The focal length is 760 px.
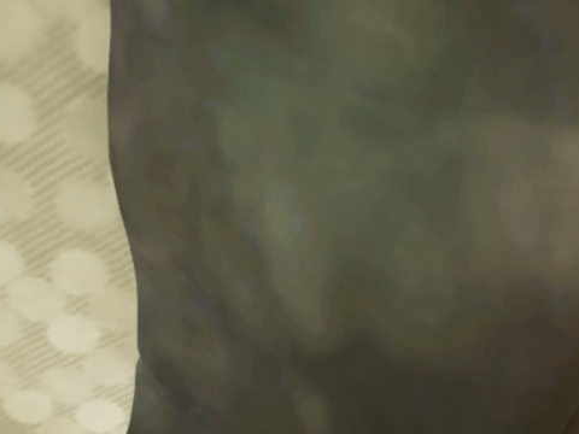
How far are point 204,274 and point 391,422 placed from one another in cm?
3.8

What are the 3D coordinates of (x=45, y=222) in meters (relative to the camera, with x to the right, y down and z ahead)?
(-0.057, 0.001, 0.177)

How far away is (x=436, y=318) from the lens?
0.347 ft

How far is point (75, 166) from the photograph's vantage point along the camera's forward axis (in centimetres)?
16.8

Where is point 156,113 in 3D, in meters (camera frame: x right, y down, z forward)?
(-0.020, -0.015, 0.113)

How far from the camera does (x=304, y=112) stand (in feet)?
0.324

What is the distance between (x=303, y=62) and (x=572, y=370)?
57 millimetres

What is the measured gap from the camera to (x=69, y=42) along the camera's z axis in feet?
0.497

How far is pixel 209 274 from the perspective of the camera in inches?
4.86

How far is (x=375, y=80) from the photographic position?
92 mm

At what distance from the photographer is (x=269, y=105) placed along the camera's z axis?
0.100m

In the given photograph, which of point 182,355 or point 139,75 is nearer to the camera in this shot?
point 139,75

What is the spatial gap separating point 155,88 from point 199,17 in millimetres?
15

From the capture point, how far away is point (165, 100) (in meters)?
0.110

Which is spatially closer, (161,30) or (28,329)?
(161,30)

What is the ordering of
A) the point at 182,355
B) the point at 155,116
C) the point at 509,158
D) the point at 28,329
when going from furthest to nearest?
1. the point at 28,329
2. the point at 182,355
3. the point at 155,116
4. the point at 509,158

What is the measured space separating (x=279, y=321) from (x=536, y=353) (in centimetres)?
3.9

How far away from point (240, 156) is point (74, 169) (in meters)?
0.073

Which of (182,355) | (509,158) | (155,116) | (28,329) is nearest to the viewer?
(509,158)

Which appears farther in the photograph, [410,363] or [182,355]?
[182,355]

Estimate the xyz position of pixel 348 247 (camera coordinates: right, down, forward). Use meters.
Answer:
(0.008, 0.004, 0.106)

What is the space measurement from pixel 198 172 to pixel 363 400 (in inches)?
1.72

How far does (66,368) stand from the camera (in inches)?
8.03
